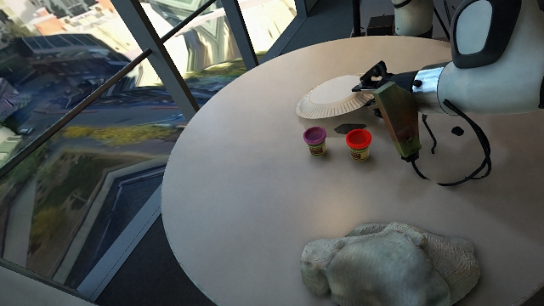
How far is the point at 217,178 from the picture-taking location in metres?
0.68

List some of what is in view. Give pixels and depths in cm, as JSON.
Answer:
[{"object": "container", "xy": [314, 152], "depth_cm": 63.1}, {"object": "gray cloth", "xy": [389, 263], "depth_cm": 37.2}]

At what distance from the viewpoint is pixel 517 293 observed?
37.8cm

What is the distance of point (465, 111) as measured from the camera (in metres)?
0.44

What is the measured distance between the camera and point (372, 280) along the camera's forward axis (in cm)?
38.2

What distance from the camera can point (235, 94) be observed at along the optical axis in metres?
0.92

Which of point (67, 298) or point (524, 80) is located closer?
point (524, 80)

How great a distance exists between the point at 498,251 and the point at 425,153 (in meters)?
0.21

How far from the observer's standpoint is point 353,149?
0.57 m

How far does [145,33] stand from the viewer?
1.81 metres

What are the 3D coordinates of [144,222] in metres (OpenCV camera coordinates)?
(-0.971, 0.529, 2.111)

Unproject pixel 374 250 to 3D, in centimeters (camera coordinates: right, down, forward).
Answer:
(14.4, 13.7, 38.9)

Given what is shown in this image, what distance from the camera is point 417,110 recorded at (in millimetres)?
505

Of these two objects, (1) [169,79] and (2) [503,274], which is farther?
(1) [169,79]

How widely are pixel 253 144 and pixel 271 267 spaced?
13.07 inches

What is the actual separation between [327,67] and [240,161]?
43.1 centimetres

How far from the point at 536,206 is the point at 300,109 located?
0.51 metres

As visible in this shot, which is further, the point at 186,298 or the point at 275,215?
the point at 186,298
